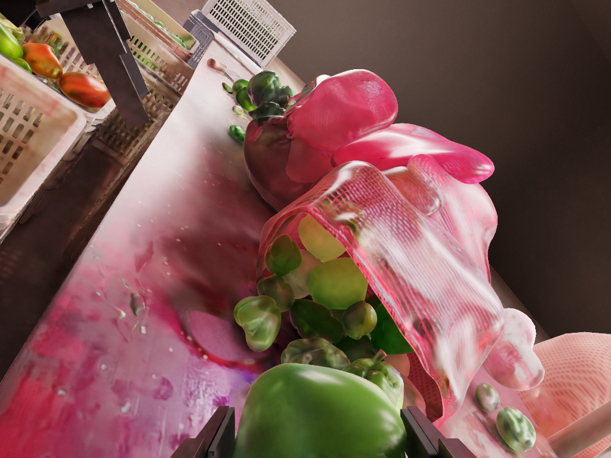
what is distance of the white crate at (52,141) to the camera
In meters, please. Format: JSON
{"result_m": 0.747}
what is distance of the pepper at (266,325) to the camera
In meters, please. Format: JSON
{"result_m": 0.481}
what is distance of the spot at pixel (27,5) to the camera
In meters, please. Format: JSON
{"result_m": 0.265}
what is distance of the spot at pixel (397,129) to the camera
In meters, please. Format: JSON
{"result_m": 0.763}
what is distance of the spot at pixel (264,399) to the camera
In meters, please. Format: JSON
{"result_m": 0.153}
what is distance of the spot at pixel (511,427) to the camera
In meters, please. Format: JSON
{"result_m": 0.854}
